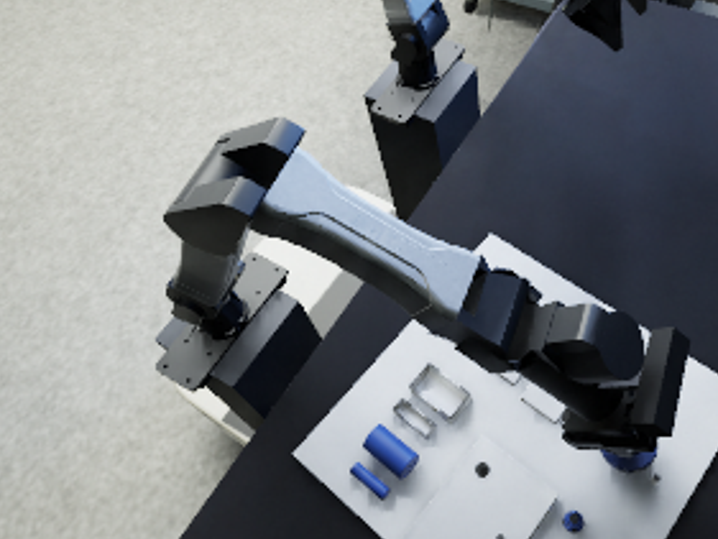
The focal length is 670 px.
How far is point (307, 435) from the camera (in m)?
0.81
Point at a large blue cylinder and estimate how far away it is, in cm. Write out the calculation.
Location: (404, 463)
Endpoints: (370, 434), (412, 469)
Size in the image = √((412 − 370)² + (469 − 434)²) = 55 px
Real size ≈ 6.1 cm
Distance = focal length × real size ÷ size in the image = 670 × 6.1 ÷ 55 = 74.3 cm
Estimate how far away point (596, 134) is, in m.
1.04
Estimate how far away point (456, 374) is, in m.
0.83
